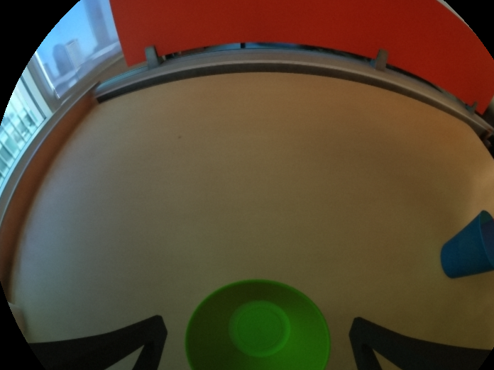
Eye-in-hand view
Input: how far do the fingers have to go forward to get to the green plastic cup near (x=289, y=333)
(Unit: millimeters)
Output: It's 53 mm.
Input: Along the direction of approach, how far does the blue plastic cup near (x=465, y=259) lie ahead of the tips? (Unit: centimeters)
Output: Still 4.1 cm.
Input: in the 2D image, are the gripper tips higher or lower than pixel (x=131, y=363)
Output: The gripper tips are higher in the 2D image.
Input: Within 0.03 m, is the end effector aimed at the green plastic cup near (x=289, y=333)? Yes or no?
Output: No.
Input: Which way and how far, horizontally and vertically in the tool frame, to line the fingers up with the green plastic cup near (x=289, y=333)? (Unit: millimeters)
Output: Go 27 mm to the right and 59 mm down.
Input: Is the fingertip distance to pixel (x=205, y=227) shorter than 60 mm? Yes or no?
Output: No.
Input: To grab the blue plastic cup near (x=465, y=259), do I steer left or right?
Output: Should be right.
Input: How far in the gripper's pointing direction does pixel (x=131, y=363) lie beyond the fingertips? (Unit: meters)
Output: I'd say 0.020 m.
